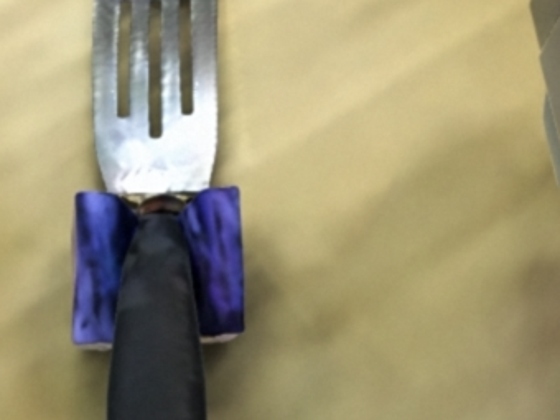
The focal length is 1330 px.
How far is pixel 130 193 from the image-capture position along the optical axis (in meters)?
0.411

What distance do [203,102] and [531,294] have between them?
124 mm

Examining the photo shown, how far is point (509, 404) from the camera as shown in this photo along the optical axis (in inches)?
16.29

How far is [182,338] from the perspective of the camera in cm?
35.4

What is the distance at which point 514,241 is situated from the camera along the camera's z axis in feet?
1.440

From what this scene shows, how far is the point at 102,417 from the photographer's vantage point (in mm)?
401

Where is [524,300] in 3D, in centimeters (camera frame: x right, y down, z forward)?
(7.8, 2.9, 43.0)

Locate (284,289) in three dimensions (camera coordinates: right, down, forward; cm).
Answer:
(0.1, 2.5, 42.5)

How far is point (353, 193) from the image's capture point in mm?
442

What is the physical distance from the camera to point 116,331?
0.357 metres

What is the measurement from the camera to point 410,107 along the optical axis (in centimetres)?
45.9

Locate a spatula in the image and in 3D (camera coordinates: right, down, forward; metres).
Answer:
[126,275], at (-0.043, 0.018, 0.370)

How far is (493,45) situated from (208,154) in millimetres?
114
